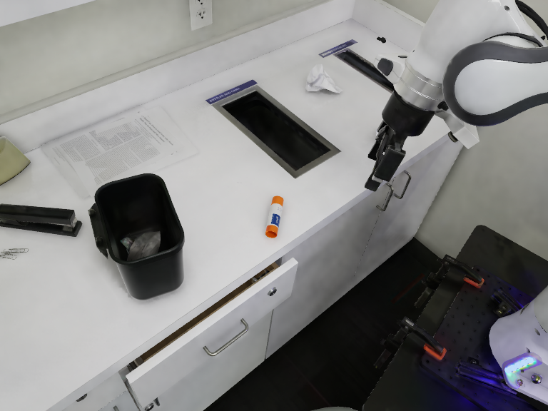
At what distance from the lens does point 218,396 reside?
1.484 metres

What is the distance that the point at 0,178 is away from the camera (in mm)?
1020

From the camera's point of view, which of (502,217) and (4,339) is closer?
(4,339)

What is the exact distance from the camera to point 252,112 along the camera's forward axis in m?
1.546

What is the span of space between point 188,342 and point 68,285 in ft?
0.854

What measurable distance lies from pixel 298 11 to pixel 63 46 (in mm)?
741

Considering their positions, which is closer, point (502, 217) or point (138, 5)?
point (138, 5)

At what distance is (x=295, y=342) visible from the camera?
5.729ft

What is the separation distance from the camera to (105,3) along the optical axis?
103.6 cm

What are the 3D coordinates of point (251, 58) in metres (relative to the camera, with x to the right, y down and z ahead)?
(-0.071, -0.466, 1.424)

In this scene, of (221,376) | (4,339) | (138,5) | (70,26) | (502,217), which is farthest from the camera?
(502,217)

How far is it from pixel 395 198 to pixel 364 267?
0.413 m

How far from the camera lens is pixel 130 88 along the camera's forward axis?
1189 mm

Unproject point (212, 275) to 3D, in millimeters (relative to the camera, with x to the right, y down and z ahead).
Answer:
(-126, 144, 923)

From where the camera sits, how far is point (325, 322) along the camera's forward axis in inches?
71.20

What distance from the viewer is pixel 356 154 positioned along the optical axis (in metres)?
1.185

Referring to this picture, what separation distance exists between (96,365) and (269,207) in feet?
1.580
